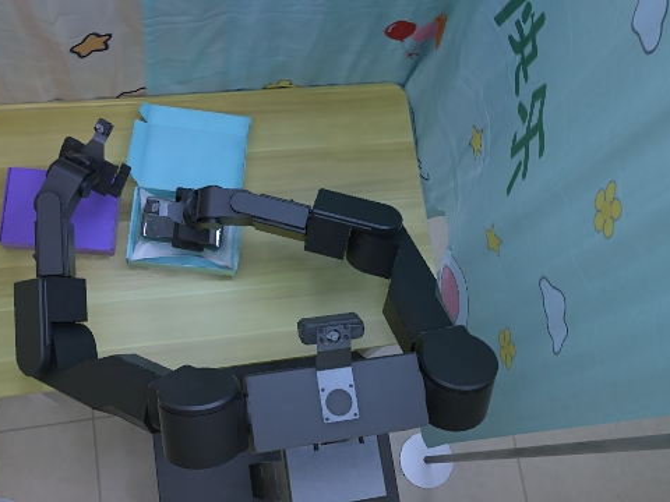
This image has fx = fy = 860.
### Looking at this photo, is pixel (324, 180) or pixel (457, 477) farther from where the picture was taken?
pixel (457, 477)

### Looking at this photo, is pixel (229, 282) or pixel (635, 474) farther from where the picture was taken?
pixel (635, 474)

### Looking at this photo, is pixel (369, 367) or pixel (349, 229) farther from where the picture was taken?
pixel (349, 229)

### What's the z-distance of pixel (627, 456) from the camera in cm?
approx. 260 centimeters

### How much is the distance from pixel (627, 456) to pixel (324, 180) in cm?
approx. 139 centimeters

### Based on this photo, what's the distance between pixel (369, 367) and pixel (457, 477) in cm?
approx. 135 centimeters

